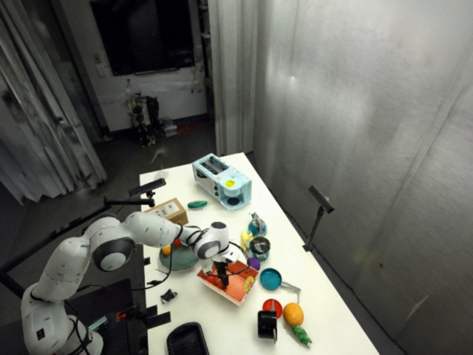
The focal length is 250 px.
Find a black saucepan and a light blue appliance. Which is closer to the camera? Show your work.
Black saucepan: at (265, 326), depth ~ 101.9 cm
Light blue appliance: at (212, 181), depth ~ 166.0 cm
Depths: 101.9 < 166.0
Closer to the camera: black saucepan
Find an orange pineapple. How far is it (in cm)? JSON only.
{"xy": [296, 313], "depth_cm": 107.3}
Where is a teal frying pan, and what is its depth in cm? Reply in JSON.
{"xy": [270, 284], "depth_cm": 126.2}
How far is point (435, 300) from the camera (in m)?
1.30
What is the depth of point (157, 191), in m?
1.86
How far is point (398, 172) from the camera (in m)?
1.29
